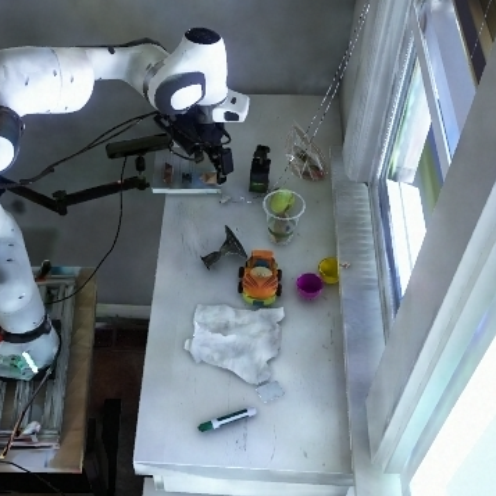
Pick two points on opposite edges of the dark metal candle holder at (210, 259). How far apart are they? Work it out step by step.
Real span ≈ 9.5 cm
Edges: (204, 263), (238, 240)
Span in the image = √((238 − 204)² + (263 − 240)²) = 41 px
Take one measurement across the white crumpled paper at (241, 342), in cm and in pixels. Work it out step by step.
Real span ≈ 19.5 cm
Edges: (190, 337), (280, 347)
Span in the image = √((280 − 190)² + (347 − 337)²) = 91 px
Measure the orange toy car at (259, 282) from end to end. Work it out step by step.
Real span ≈ 12.8 cm
Edges: (259, 250), (259, 305)
Span in the image = 305 − 250 = 55 px
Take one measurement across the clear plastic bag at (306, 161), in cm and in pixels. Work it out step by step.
Real span ≈ 14.2 cm
Edges: (286, 138), (322, 179)
Span in the image = √((322 − 286)² + (179 − 138)²) = 55 px
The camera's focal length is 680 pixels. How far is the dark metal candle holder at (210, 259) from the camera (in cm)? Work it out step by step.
Depth = focal length × real span / span in the image = 680 × 9.5 / 41 = 157.6 cm
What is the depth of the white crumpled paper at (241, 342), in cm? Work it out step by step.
Depth = focal length × real span / span in the image = 680 × 19.5 / 91 = 145.7 cm
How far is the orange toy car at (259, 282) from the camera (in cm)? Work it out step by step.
Depth = focal length × real span / span in the image = 680 × 12.8 / 55 = 158.3 cm
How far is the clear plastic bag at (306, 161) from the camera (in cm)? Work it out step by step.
Depth = focal length × real span / span in the image = 680 × 14.2 / 55 = 175.6 cm
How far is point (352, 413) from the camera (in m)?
1.293
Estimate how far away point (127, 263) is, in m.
2.617
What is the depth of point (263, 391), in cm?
140.9
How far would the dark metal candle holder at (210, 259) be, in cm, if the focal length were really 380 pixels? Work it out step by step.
Depth = focal length × real span / span in the image = 380 × 9.5 / 41 = 88.0 cm
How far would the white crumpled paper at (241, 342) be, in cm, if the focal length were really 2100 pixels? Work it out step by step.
Depth = focal length × real span / span in the image = 2100 × 19.5 / 91 = 450.0 cm
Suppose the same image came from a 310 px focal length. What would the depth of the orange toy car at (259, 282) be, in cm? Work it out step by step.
Depth = focal length × real span / span in the image = 310 × 12.8 / 55 = 72.1 cm
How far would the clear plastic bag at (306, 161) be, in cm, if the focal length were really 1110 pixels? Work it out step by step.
Depth = focal length × real span / span in the image = 1110 × 14.2 / 55 = 286.6 cm
